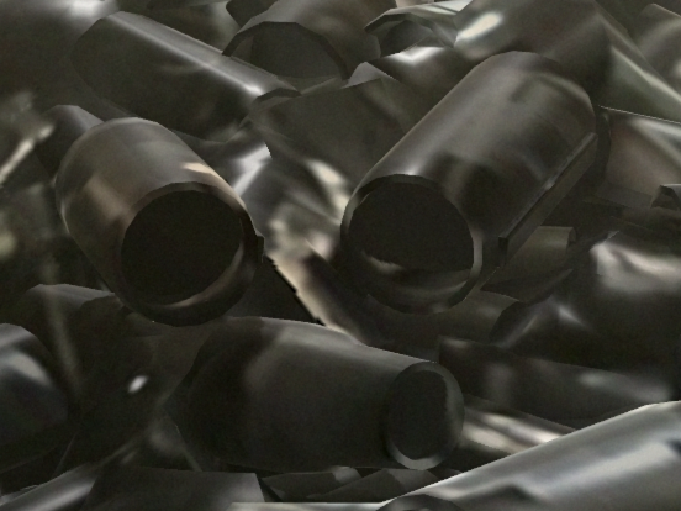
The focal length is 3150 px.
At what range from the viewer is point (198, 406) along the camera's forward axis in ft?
1.465

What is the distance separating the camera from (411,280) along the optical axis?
471 millimetres

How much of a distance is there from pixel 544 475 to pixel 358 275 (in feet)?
0.366

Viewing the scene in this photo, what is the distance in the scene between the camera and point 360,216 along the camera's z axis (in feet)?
1.533

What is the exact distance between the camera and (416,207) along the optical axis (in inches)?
18.75

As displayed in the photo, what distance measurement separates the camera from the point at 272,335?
1.448ft

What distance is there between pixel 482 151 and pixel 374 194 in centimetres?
1.8

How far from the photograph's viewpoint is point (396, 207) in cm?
47.7

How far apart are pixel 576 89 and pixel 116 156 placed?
0.080 meters

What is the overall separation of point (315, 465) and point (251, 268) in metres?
0.030

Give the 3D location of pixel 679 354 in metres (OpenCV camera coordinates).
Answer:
(0.048, 0.014, 0.444)

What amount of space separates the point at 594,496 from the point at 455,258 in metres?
0.122

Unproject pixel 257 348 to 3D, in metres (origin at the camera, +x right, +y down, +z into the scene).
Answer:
(-0.012, 0.013, 0.440)

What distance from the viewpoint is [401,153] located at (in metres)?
0.463

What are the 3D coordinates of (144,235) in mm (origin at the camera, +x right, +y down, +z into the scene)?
(-28, -3, 455)

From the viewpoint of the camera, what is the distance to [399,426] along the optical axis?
1.434 feet

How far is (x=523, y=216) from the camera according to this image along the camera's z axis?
467 mm

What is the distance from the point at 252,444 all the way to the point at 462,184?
0.050 metres
